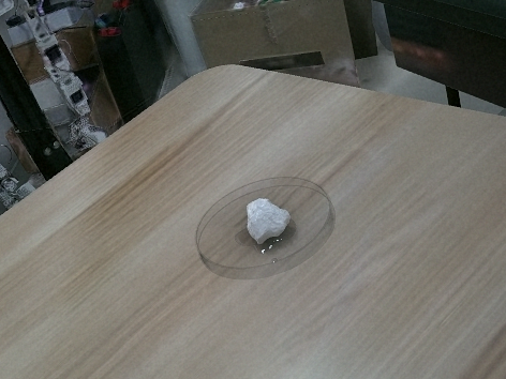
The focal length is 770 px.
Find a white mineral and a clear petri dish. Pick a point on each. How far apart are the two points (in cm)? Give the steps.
White mineral: pixel (268, 215), depth: about 48.2 cm
Clear petri dish: pixel (216, 233), depth: about 51.3 cm
Offset across the image: about 3.5 cm
Depth offset = 51.3 - 48.2 = 3.1 cm
Straight-line distance = sqrt(offset across the image^2 + depth offset^2) = sqrt(3.5^2 + 3.1^2) = 4.7 cm
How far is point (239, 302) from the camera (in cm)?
45.6
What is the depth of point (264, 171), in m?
0.56
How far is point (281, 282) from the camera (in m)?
0.46
